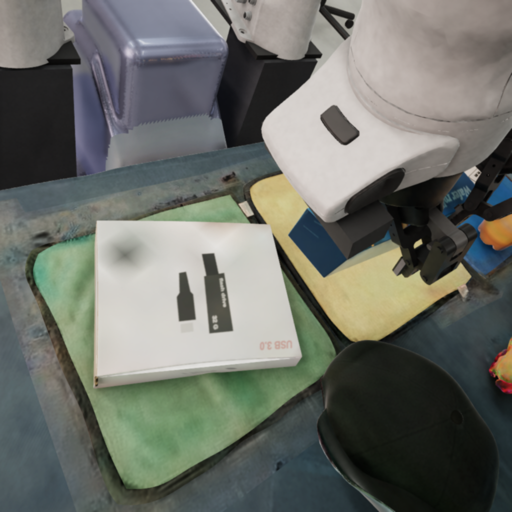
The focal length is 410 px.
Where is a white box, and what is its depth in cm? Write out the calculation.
Pixel: (173, 327)
Endpoints: (95, 304), (289, 304)
Span in the image = 289 - 95 = 194 px
Real span ≈ 20.1 cm
Distance from the camera = focal length * real span / span in the image = 410 * 20.1 / 194 = 42.5 cm
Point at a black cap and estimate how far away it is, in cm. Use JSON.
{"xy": [389, 431], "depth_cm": 36.9}
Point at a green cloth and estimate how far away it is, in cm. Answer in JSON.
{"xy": [139, 462], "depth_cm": 36.3}
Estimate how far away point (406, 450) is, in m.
0.36
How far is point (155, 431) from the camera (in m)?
0.38
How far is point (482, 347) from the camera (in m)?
0.57
